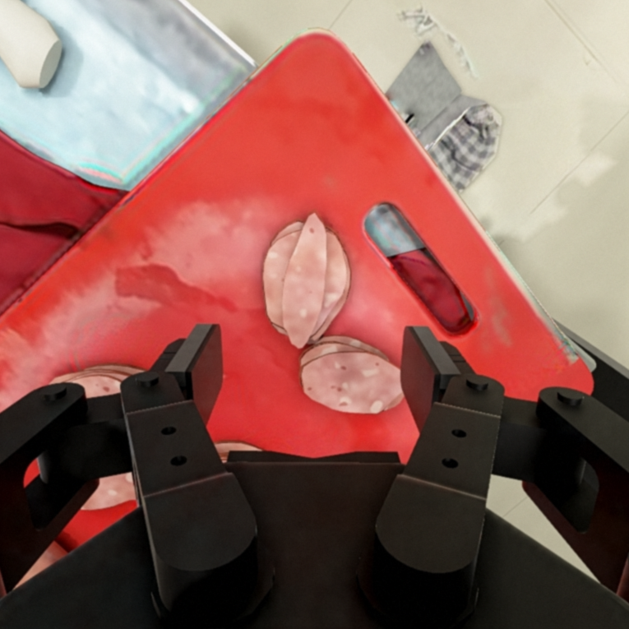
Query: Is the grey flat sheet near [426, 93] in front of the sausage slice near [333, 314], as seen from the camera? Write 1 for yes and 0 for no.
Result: 0
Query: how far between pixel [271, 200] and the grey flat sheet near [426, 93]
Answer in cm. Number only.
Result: 94.5
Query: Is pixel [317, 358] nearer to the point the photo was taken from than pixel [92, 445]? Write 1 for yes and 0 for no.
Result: 0
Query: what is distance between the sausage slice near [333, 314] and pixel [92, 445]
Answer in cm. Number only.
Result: 16.9
